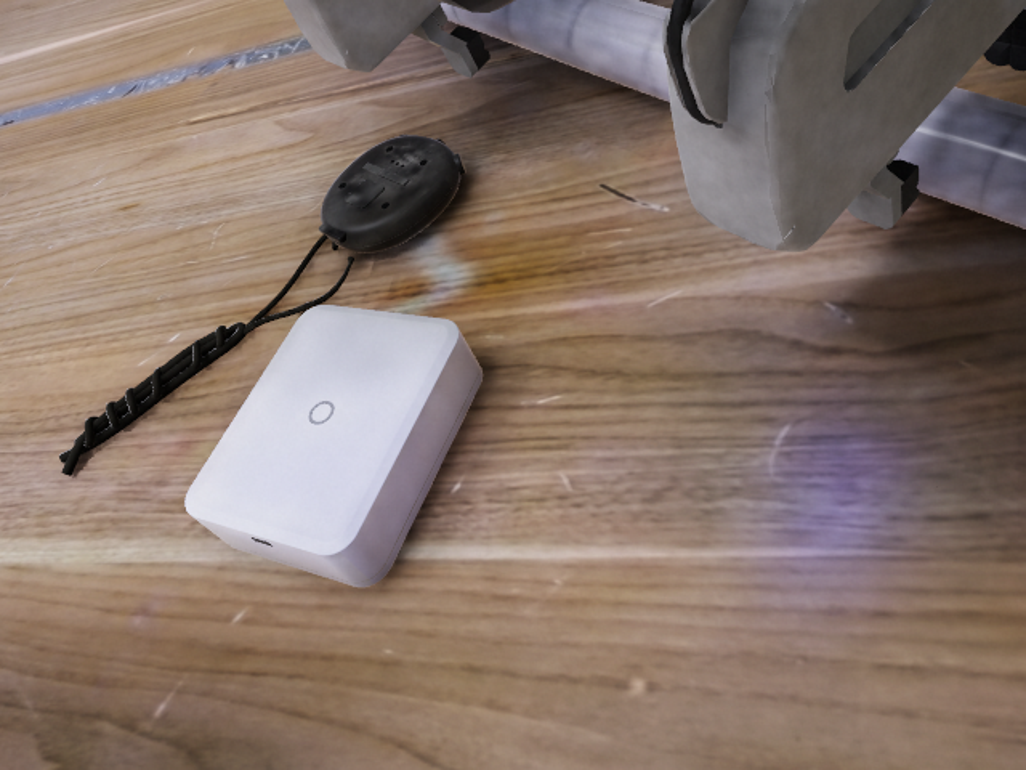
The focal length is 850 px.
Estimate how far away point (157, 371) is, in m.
0.379
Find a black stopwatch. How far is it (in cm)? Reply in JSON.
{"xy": [409, 175], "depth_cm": 39.1}
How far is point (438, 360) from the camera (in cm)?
30.3
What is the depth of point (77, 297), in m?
0.456
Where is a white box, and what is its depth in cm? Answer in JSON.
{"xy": [329, 462], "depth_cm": 29.1}
